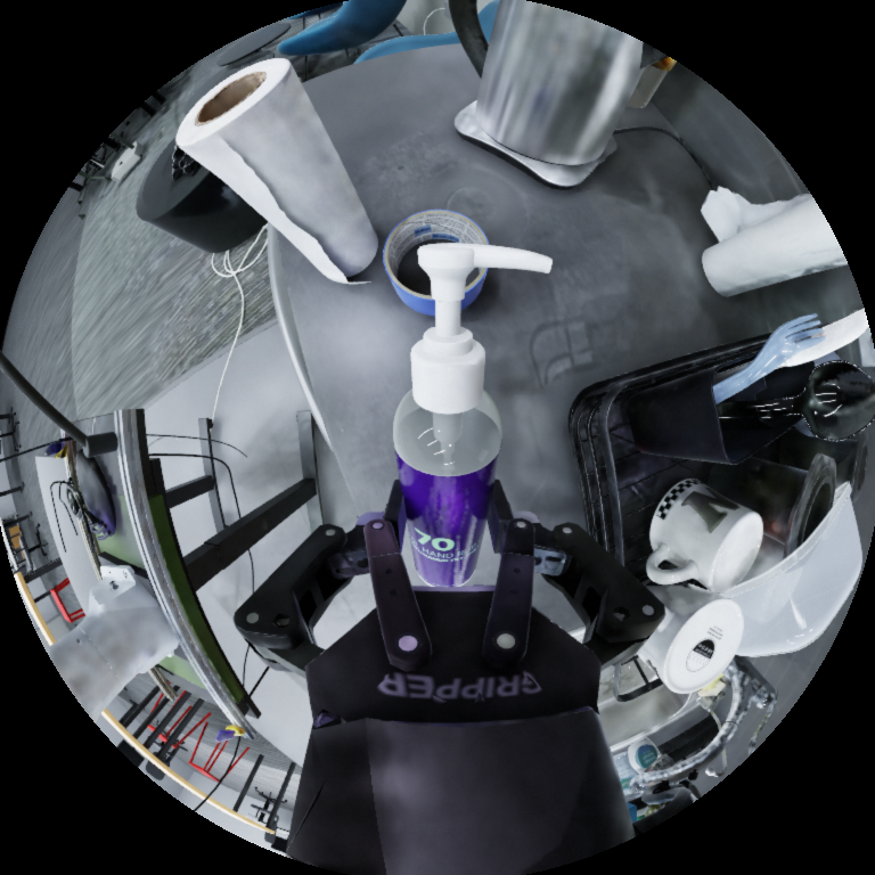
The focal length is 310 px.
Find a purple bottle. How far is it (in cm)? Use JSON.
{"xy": [451, 454], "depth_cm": 11.0}
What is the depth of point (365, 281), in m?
0.250
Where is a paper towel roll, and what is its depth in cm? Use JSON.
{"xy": [730, 259], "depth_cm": 18.7}
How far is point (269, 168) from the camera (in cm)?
9.4
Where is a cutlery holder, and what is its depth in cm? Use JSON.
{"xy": [686, 414], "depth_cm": 14.0}
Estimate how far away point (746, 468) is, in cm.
17.8
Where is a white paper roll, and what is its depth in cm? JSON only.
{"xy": [275, 178], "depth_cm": 10.3}
